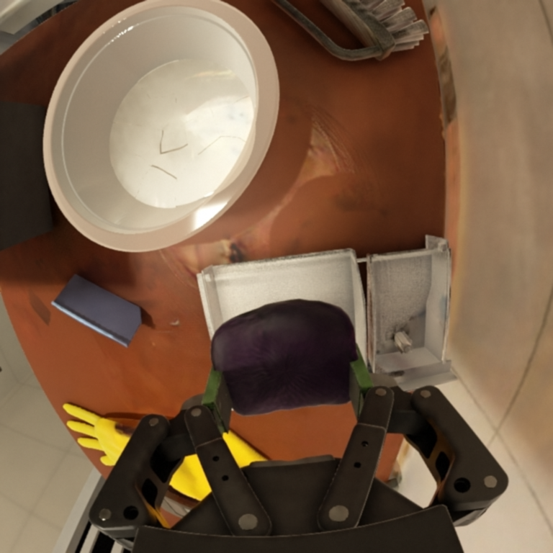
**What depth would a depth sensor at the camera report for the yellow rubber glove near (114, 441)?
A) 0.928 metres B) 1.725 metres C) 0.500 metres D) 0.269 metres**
D)

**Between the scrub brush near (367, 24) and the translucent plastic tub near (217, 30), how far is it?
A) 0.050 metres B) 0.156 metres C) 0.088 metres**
C)

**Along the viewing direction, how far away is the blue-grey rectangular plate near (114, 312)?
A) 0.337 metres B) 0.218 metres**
B)

